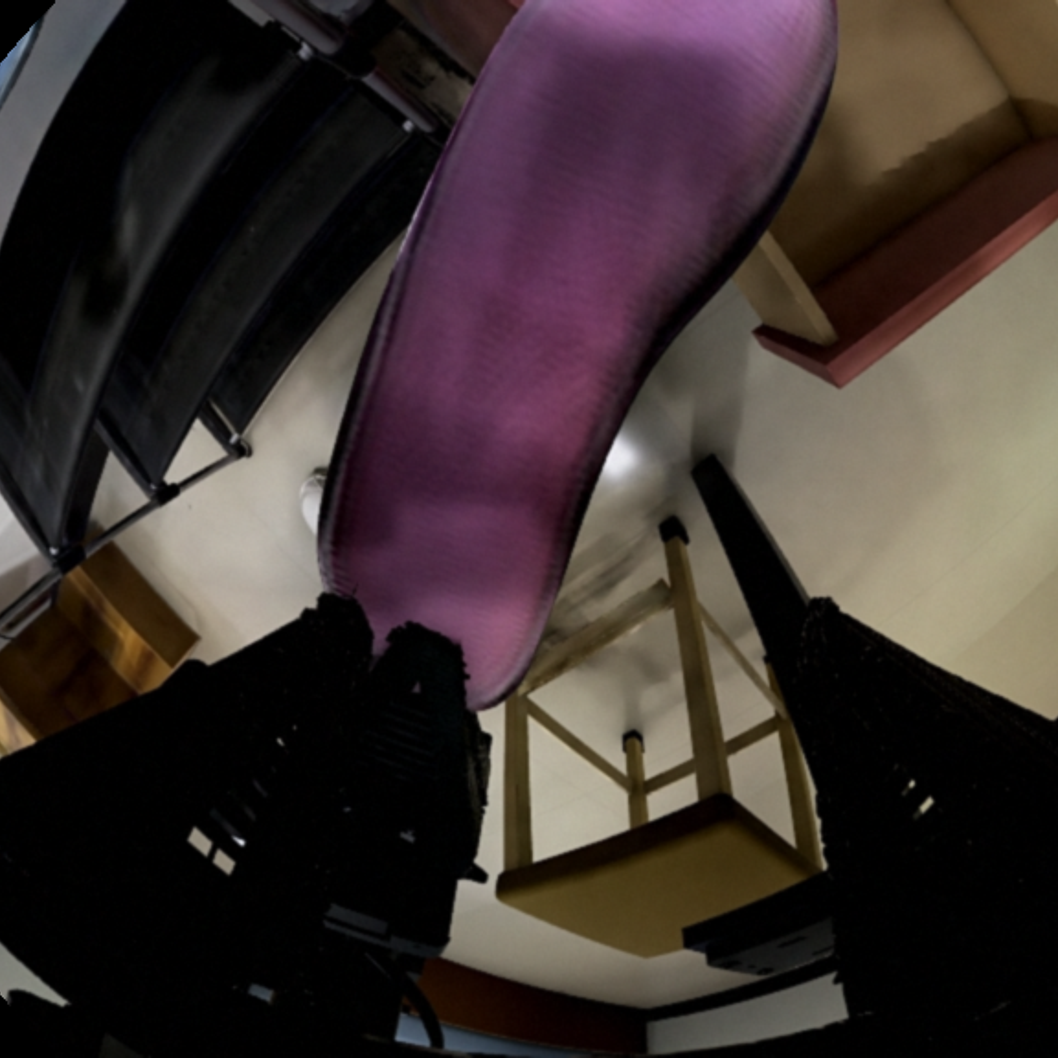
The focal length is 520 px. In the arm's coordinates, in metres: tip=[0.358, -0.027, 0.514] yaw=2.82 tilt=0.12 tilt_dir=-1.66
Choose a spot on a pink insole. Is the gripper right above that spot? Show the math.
Pink insole: pixel (715, 127)
Going straight down, the gripper lands at: (600, 341)
Error right in the picture ≈ 0.026 m
Error up in the picture ≈ 0.103 m
Picture right, in the arm's axes = (cos(yaw), sin(yaw)) = (cos(2.82), sin(2.82)) = (-0.949, 0.316)
Picture up, in the arm's axes = (-sin(yaw), cos(yaw)) = (-0.316, -0.949)
Move = error right × picture right + error up × picture up = 0.026 × (-0.949, 0.316) + 0.103 × (-0.316, -0.949) = (-0.057, -0.090) m
Goal = tip + move = (0.358, -0.027) + (-0.057, -0.090) = (0.301, -0.117) m
Distance to move = √((-0.057)² + (-0.090)²) = 0.107 m
Lined up (within 0.02 m)? 0.107 ≥ 0.02, so no
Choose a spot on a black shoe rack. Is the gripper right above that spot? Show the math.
Black shoe rack: pixel (160, 261)
Going straight down, the gripper lands at: (600, 341)
Error right in the picture ≈ -0.291 m
Error up in the picture ≈ 0.114 m
Picture right, in the arm's axes = (cos(yaw), sin(yaw)) = (cos(2.82), sin(2.82)) = (-0.949, 0.316)
Picture up, in the arm's axes = (-sin(yaw), cos(yaw)) = (-0.316, -0.949)
Move = error right × picture right + error up × picture up = -0.291 × (-0.949, 0.316) + 0.114 × (-0.316, -0.949) = (0.240, -0.200) m
Goal = tip + move = (0.358, -0.027) + (0.240, -0.200) = (0.598, -0.227) m
Distance to move = √(0.240² + (-0.200)²) = 0.312 m
Lined up (within 0.02 m)? 0.312 ≥ 0.02, so no
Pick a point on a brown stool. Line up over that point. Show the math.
Brown stool: pixel (704, 873)
Going straight down, the gripper lands at: (600, 341)
Error right in the picture ≈ 0.107 m
Error up in the picture ≈ -0.369 m
Picture right, in the arm's axes = (cos(yaw), sin(yaw)) = (cos(2.82), sin(2.82)) = (-0.949, 0.316)
Picture up, in the arm's axes = (-sin(yaw), cos(yaw)) = (-0.316, -0.949)
Move = error right × picture right + error up × picture up = 0.107 × (-0.949, 0.316) + (-0.369) × (-0.316, -0.949) = (0.015, 0.384) m
Goal = tip + move = (0.358, -0.027) + (0.015, 0.384) = (0.373, 0.357) m
Distance to move = √(0.015² + 0.384²) = 0.384 m
Lined up to begin with (within 0.02 m)? 0.384 ≥ 0.02, so no
